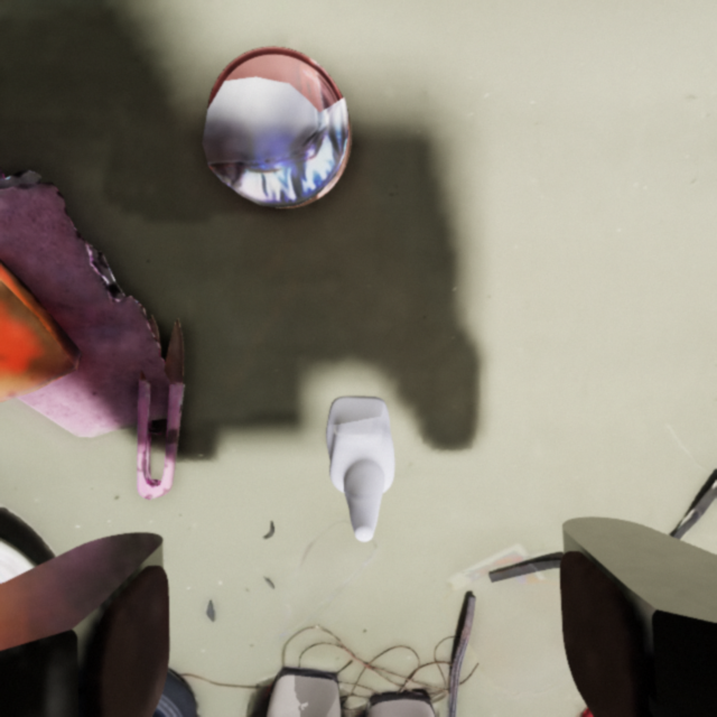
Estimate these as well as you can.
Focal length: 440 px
point (690, 562) camera distance (cm): 8.5
point (42, 333) camera distance (cm): 19.9
the pink snips located at (145, 481) camera distance (cm): 23.4
the round tin located at (267, 94) camera distance (cm): 18.0
point (219, 84) camera distance (cm): 17.9
